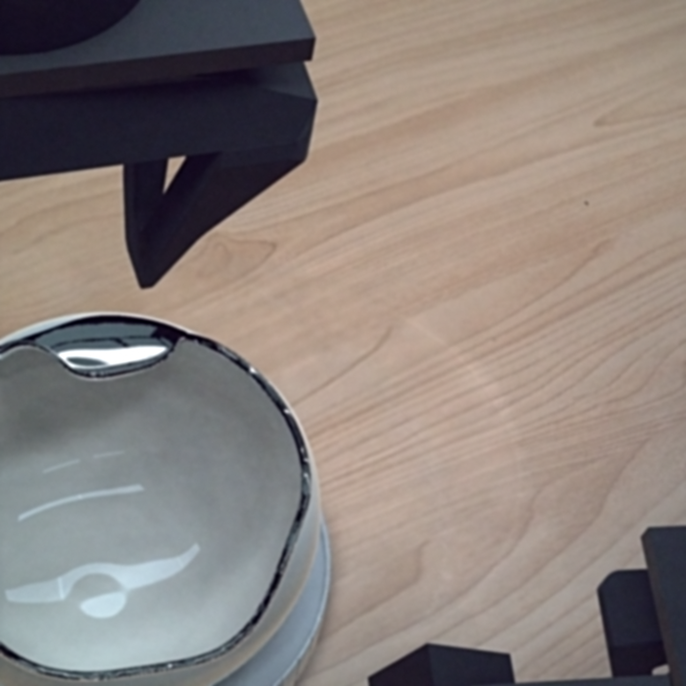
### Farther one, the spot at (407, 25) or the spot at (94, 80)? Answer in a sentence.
Of the spot at (407, 25) and the spot at (94, 80), the more remote from the camera is the spot at (407, 25).

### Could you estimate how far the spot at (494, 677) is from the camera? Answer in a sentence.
In camera coordinates, the spot at (494, 677) has a depth of 18.1 inches.

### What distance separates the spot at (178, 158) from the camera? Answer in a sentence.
The camera depth at the spot at (178, 158) is 35.0 inches.

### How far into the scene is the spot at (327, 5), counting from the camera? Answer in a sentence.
The photo places the spot at (327, 5) at a depth of 38.1 inches.

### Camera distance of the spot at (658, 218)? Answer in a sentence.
Looking through the camera, the spot at (658, 218) is about 35.6 inches away.

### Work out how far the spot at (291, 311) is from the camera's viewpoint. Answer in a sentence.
The depth of the spot at (291, 311) is 33.1 inches.

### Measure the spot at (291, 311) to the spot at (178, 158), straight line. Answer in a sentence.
As the crow flies, the spot at (291, 311) to the spot at (178, 158) is 3.8 inches.

